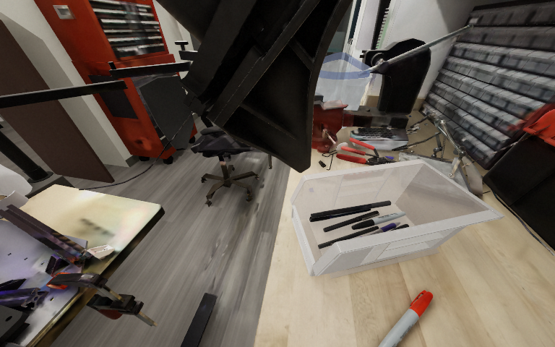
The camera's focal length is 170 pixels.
Operator: Guess how far the thin black stick pen at (321, 246) is from the lens.
[A] 19 centimeters
[B] 33 centimeters
[C] 6 centimeters
[D] 11 centimeters
Robot: B
Operator: Say the depth of the translucent container at (429, 219).
[A] 59 centimeters
[B] 34 centimeters
[C] 102 centimeters
Robot: B
Operator: Compute the depth of the point at (209, 11) in camera coordinates.
[A] 8 centimeters
[B] 13 centimeters
Robot: A
Operator: Is the camera more than 10 centimeters away from the red-capped marker at (397, 337)?
[A] No
[B] Yes
Robot: B
Operator: Checking: how far is the thin black stick pen at (321, 246) from the red-capped marker at (397, 337)?
[A] 30 centimeters
[B] 60 centimeters
[C] 15 centimeters
Robot: C
